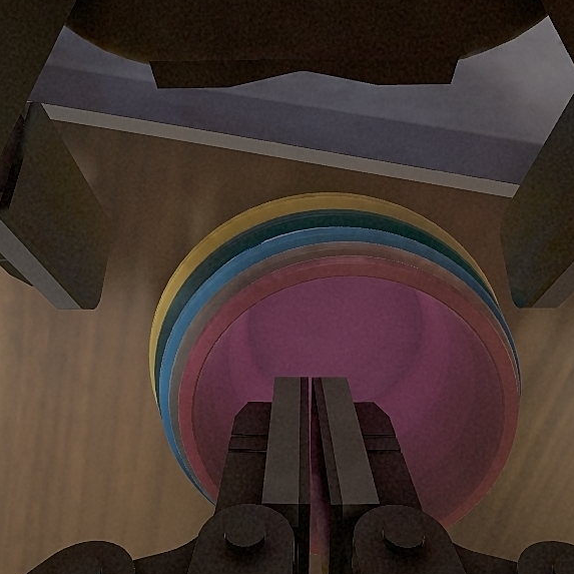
Am I right that the spot at pixel (253, 524) is closer to the camera than the grey cup @ (194, 329), or not? Yes or no?
Answer: Yes
Am I right that the spot at pixel (57, 86) is closer to the camera than the spot at pixel (524, 332), or not? Yes or no?
Answer: Yes
Am I right that the spot at pixel (305, 506) is closer to the camera than the spot at pixel (101, 96), or not? Yes or no?
Answer: Yes
Am I right that the spot at pixel (112, 553) is closer to the camera than the spot at pixel (276, 122), or not? Yes or no?
Answer: Yes
Tell me the distance between the grey cup @ (194, 329) and the spot at pixel (305, 506). Give it in inches.
Answer: 1.9 inches
Estimate the distance that separates the spot at pixel (253, 524) and the spot at pixel (276, 122). Give it in inches.
Answer: 3.0 inches
Taking depth into account, what's the distance between the spot at pixel (57, 86) and the spot at pixel (101, 96)? Give it in inches.
Answer: 0.4 inches
